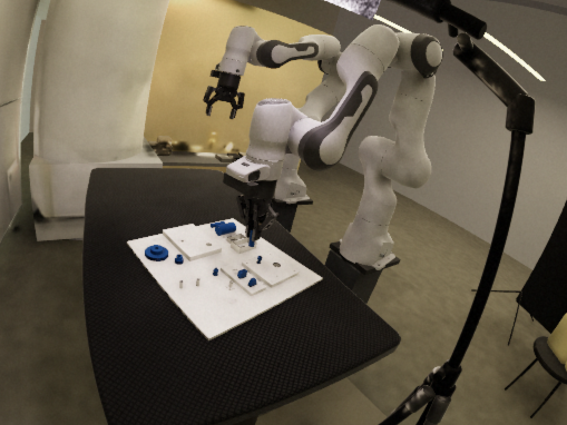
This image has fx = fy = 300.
1. Under 0.3 m from the camera, the white board near (221,297)?
no
2. Under 0.6 m from the camera, the seat near (561,376)?
no
3. Under 0.1 m from the camera, the spot at (162,417)?
no
4. Under 0.3 m from the camera, the spot at (313,167)?
no
5. Under 1 m from the camera, the spot at (137,280)?
yes
